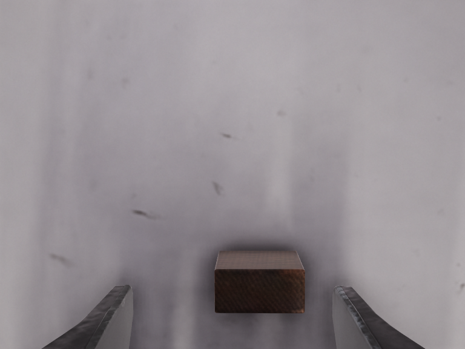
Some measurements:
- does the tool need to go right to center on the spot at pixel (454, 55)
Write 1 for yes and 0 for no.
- 1
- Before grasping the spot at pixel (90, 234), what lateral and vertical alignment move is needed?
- 5.5cm to the left and 2.6cm up
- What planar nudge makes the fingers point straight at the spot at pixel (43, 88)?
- 7.2cm to the left and 8.2cm up
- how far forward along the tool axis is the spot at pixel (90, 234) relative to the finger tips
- 2.2cm
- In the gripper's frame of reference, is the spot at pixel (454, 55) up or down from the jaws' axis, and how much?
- 9.4cm up
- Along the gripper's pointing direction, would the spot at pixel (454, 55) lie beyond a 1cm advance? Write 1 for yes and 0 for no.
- 1
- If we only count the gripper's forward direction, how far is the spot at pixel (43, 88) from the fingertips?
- 2.9cm
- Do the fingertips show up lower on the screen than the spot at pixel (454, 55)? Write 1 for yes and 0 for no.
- 1
